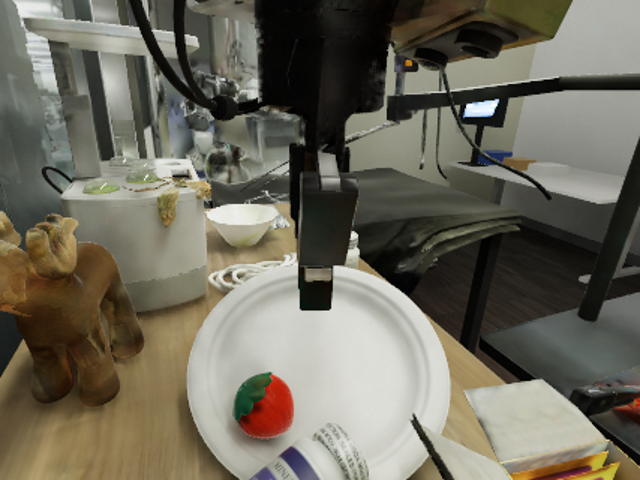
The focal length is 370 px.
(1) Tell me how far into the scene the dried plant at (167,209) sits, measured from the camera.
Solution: 38.9 cm.
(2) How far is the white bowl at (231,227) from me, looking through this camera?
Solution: Estimated at 58.9 cm.
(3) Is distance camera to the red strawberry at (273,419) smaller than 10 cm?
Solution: No
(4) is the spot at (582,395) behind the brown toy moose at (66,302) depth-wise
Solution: Yes
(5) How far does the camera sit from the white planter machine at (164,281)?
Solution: It's 42.3 cm away.
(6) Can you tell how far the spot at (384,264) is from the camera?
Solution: Roughly 111.3 cm.
